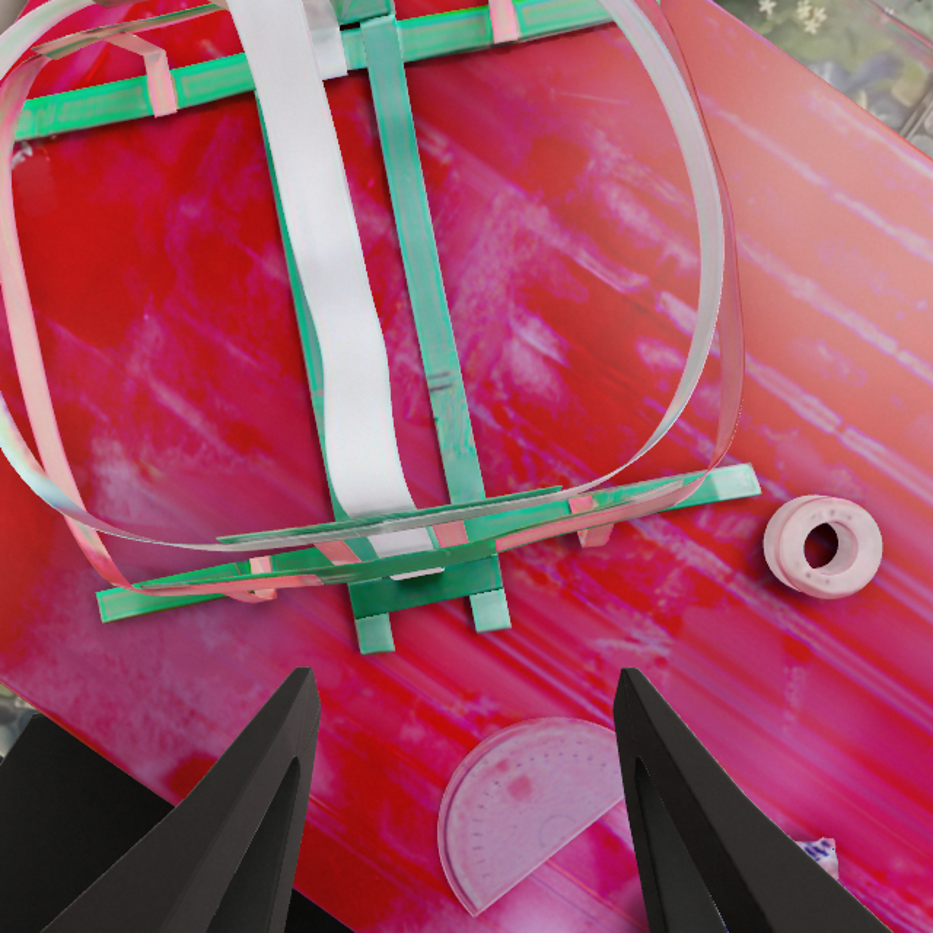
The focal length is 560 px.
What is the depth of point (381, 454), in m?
0.146
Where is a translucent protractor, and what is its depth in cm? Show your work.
Location: (487, 793)
Opposite edges: (440, 860), (605, 727)
Apparent size = sqrt((605 - 440)^2 + (860 - 727)^2) = 212 px
True size ≈ 9.5 cm
Depth = focal length * true size / apparent size = 560 * 9.5 / 212 = 25.1 cm
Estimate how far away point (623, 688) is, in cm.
10.6
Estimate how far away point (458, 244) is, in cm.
24.5
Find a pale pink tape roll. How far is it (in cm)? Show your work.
Location: (824, 582)
Opposite edges: (822, 495), (822, 599)
Apparent size = 599 - 495 = 104 px
True size ≈ 4.3 cm
Depth = focal length * true size / apparent size = 560 * 4.3 / 104 = 23.2 cm
